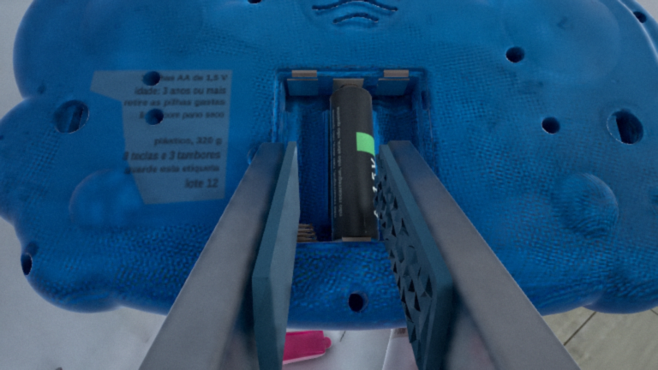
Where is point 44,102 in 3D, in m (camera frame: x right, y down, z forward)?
(-0.088, -0.026, 0.115)

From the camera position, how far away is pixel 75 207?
0.102 meters

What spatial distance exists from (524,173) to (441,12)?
0.204 ft

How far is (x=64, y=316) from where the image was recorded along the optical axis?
293mm

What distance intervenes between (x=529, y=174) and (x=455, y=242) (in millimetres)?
73

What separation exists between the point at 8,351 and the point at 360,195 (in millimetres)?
288

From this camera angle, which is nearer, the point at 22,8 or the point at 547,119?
the point at 547,119

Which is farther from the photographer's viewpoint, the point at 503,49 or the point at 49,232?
the point at 503,49

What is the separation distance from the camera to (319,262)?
101mm

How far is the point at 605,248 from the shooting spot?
10.4 cm

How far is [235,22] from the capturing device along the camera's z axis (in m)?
0.125

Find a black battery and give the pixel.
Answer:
(351, 152)

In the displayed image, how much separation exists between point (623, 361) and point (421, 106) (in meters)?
1.755

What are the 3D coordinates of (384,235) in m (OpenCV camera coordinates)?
(0.012, 0.011, 0.083)

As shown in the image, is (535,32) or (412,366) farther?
(412,366)

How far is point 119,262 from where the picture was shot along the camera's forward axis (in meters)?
0.099

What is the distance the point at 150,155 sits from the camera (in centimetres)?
11.0

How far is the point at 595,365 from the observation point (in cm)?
135.3
